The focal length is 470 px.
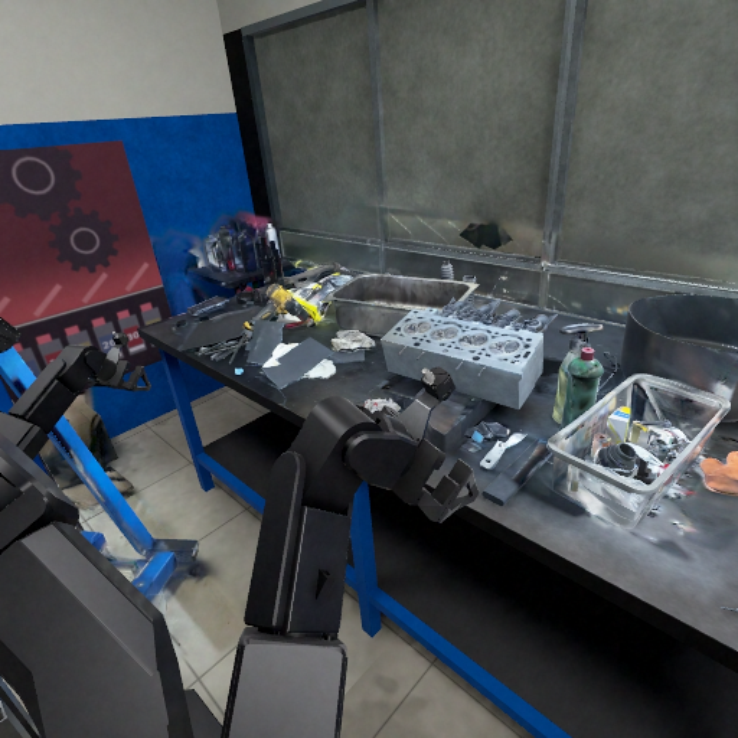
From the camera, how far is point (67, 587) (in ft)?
1.195

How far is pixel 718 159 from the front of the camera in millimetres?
1412

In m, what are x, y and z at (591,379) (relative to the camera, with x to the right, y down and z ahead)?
(0.468, 0.023, 0.993)

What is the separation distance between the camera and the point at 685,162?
146.9cm

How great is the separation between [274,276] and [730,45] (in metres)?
1.652

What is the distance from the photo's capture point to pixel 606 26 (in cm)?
147.7

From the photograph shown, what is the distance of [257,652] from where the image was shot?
0.353 metres

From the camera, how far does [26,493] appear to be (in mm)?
388

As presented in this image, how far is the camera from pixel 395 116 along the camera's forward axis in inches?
83.77

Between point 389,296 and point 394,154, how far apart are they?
0.748m

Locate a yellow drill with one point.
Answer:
(277,303)

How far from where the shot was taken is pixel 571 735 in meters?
1.150

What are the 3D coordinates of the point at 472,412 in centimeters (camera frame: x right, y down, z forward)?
(25.1, 10.7, 115.3)

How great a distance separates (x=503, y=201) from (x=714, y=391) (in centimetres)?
117.5

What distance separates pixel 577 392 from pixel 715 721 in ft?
2.992

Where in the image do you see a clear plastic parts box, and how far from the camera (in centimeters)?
[574,483], 90.7 centimeters

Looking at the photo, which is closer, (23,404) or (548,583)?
(23,404)

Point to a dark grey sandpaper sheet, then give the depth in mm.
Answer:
[306, 359], 1534 mm

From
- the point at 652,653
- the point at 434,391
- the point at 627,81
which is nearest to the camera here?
the point at 434,391

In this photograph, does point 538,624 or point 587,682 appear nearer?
point 587,682
